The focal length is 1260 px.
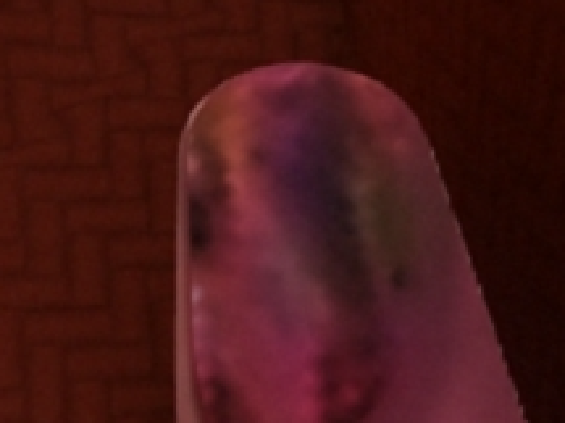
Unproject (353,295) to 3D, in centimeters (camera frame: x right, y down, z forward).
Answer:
(0.7, 0.9, 13.2)

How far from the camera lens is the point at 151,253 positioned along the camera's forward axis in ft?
0.788

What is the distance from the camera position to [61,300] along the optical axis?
23.6cm

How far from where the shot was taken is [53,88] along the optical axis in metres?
0.249

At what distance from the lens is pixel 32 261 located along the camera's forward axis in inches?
9.36

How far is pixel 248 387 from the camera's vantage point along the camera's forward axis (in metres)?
0.128

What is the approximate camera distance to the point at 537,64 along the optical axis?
0.166m

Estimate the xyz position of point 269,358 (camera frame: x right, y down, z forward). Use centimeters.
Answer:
(-0.1, 1.5, 12.9)

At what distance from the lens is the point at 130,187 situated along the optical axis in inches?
9.61

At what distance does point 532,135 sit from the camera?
0.551ft

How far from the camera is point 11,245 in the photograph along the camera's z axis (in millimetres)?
238

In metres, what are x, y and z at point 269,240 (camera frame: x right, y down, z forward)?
(-0.001, 0.003, 0.133)
